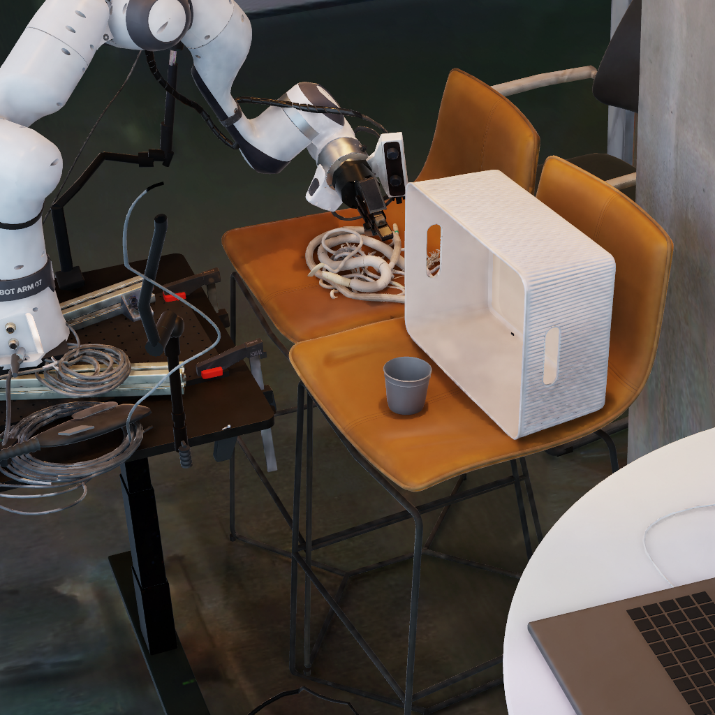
nearer to lens (pixel [353, 221] / the tan leather chair @ [348, 385]) - The tan leather chair @ [348, 385].
d(pixel [512, 621], the thick white rope @ [384, 283]) - 1.33 metres.
farther of the thick white rope @ [384, 283] and pixel [512, 621] - The thick white rope @ [384, 283].
distance from camera to the grey cup @ [399, 390] - 2.67 metres.
depth at the white bin @ [538, 318] - 2.48 metres.
pixel [250, 229] camera depth - 3.20 metres.
pixel [200, 703] depth estimate - 3.03 metres.
depth at pixel [351, 264] - 3.07 metres.
